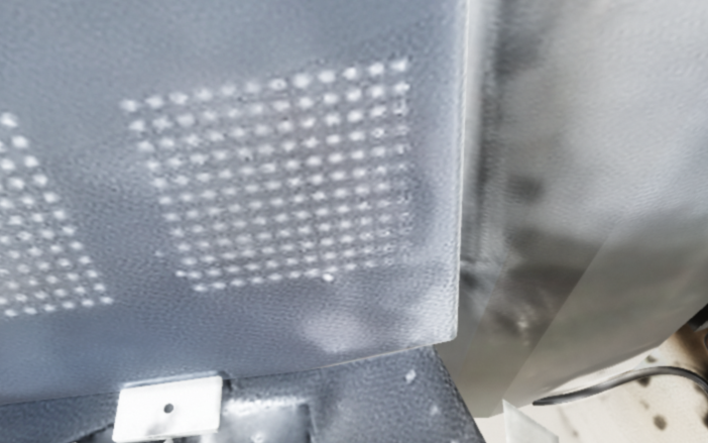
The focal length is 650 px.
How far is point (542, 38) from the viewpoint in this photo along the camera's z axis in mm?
210

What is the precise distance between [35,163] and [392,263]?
0.108 metres

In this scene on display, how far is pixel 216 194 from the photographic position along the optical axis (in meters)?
0.182

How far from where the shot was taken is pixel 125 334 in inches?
8.70

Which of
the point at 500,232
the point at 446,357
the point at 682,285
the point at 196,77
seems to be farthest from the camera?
the point at 446,357

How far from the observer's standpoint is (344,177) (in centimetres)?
18.2

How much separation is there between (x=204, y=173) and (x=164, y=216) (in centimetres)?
2.0

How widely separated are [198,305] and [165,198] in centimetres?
4.8

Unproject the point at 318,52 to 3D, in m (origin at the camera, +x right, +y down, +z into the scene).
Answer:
(-0.008, -0.040, 0.154)

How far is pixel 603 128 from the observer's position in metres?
0.242

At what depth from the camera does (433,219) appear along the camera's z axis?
198 millimetres

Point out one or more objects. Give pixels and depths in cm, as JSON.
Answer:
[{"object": "silver bracket", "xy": [145, 403], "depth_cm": 23.6}]

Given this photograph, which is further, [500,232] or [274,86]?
[500,232]

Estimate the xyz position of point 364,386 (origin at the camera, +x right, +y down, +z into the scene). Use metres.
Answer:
(0.004, 0.062, 0.244)

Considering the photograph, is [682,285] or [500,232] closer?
[500,232]

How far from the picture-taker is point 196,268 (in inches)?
7.95

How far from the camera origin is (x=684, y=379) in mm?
625

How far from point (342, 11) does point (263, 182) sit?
0.054m
